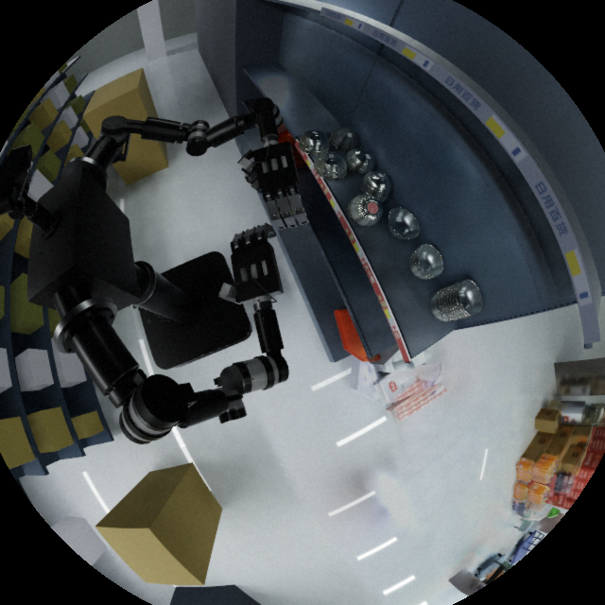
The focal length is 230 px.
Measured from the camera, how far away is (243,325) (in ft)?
4.162

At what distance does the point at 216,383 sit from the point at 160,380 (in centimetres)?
30.8

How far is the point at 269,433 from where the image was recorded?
150.7cm

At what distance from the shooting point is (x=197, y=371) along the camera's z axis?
4.997 ft

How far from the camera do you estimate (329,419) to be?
1.593 meters

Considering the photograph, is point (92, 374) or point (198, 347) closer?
point (92, 374)

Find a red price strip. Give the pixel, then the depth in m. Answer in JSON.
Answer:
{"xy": [334, 202], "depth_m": 0.942}

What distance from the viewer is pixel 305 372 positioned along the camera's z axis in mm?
1643

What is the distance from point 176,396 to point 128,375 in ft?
0.349

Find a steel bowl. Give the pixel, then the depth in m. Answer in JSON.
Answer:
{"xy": [364, 212], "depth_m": 0.846}

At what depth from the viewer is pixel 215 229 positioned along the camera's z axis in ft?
5.794

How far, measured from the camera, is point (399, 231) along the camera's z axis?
0.949 meters

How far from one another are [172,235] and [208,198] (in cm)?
46.6

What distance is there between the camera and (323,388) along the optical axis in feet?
5.371

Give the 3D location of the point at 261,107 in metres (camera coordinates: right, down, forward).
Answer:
(-0.118, -0.561, 0.497)

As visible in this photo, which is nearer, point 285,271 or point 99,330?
point 99,330

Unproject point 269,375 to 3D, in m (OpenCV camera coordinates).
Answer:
(-0.064, 0.143, 0.435)

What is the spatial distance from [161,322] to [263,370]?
3.509 feet

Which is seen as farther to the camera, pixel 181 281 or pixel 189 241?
pixel 189 241
